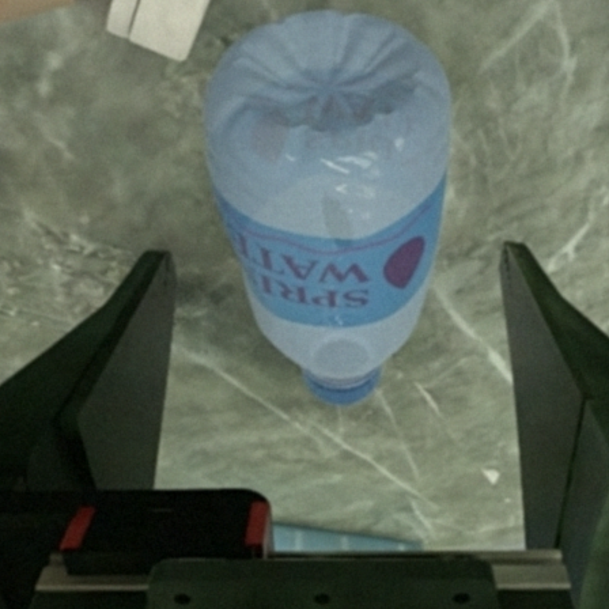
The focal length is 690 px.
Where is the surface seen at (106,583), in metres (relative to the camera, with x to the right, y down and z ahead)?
(-0.029, 0.041, 0.111)

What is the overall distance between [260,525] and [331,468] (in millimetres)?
290

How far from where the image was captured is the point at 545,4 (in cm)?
18.8

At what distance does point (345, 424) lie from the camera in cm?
36.0

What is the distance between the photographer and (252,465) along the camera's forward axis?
0.395m

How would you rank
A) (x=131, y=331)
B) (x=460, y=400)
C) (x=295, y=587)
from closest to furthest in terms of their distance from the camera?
(x=295, y=587), (x=131, y=331), (x=460, y=400)

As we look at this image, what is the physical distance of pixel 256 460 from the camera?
1.282ft

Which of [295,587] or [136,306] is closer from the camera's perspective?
[295,587]

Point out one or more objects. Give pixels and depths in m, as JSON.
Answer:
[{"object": "small blue bottle", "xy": [317, 219], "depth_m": 0.161}]

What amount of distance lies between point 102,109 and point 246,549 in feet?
0.538

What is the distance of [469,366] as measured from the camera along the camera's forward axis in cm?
31.9

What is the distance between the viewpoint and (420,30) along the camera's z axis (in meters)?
0.196

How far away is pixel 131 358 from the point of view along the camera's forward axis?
0.516 feet

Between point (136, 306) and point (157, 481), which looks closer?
point (136, 306)

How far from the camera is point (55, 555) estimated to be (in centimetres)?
11.6

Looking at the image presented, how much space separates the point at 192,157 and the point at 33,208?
66 mm

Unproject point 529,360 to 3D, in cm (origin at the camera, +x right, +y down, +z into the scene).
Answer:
(5.3, 1.3, 16.1)

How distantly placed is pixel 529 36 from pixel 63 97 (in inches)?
5.81
